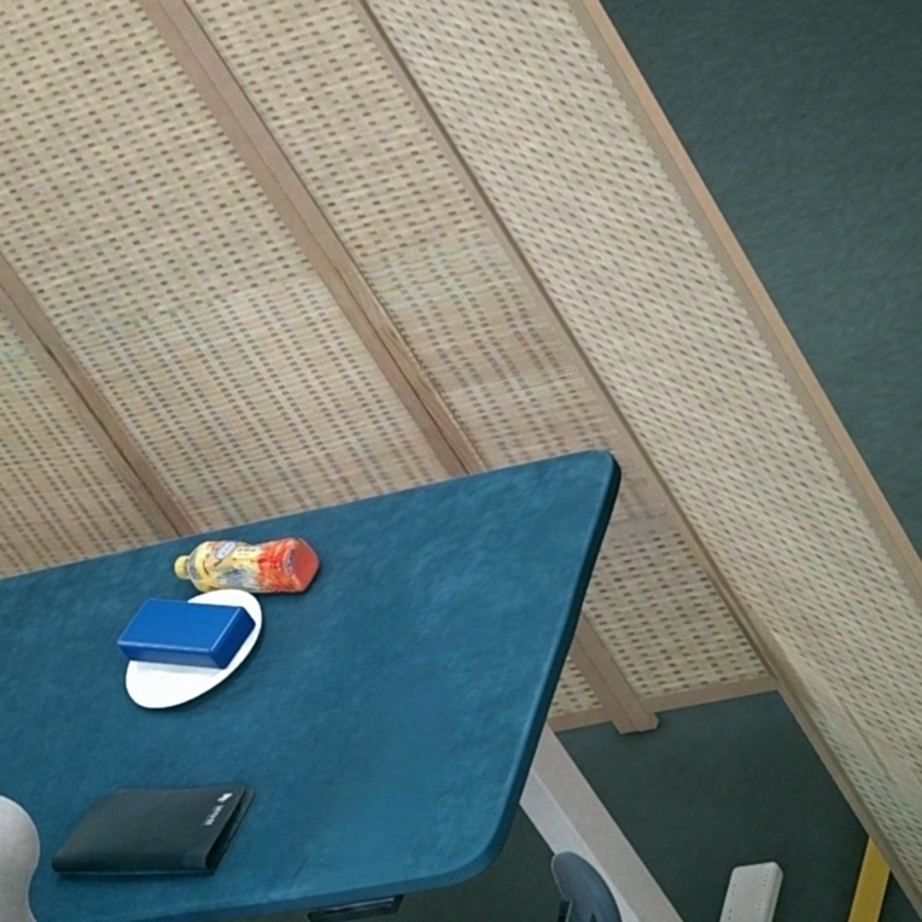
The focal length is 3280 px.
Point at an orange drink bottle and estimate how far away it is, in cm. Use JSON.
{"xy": [268, 564], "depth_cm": 424.4}
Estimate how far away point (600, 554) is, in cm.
470.3
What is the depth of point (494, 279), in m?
4.395
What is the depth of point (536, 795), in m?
4.064
